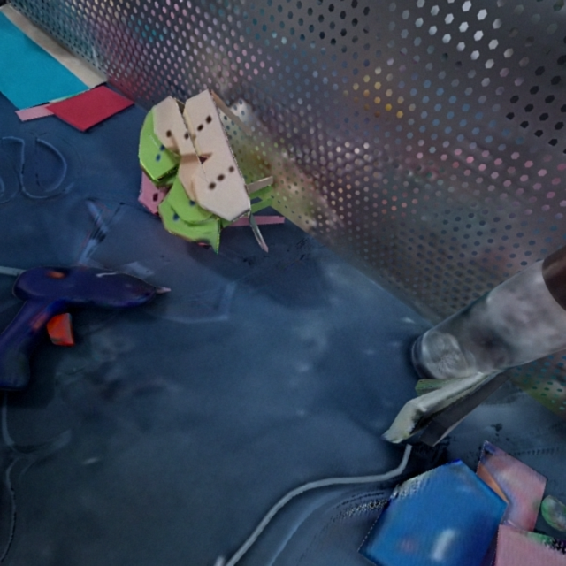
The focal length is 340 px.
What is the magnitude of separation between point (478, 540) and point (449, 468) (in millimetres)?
58

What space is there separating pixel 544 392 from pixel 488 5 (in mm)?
366

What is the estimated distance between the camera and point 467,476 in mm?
313

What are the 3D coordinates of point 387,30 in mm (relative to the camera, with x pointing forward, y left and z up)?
(250, -77, 184)

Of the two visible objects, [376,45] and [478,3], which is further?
[376,45]

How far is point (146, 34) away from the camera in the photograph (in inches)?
15.08

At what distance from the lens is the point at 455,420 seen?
10.63 inches

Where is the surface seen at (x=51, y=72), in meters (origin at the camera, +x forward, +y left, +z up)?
(0.459, 0.310, 0.282)

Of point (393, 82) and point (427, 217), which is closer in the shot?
point (393, 82)

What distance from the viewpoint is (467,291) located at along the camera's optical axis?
34.7 cm

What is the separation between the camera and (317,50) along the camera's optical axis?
0.29 meters

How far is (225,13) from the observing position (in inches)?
12.36

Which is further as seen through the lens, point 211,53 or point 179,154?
point 211,53

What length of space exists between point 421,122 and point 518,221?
11.3 cm

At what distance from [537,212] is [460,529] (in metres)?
0.27

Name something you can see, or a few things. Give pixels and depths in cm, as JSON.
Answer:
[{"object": "blue paper scrap", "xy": [453, 499], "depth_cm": 30.0}, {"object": "cream paper craft", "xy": [205, 130], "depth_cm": 32.6}, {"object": "perforated metal screen", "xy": [477, 88], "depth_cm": 24.1}, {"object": "pink paper sheet", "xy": [520, 493], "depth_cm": 32.6}, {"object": "white cord", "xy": [300, 489], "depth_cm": 27.8}, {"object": "dark blue glue gun", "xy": [37, 296], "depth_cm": 29.0}]

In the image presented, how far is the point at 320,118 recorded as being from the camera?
0.32m

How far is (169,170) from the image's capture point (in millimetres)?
346
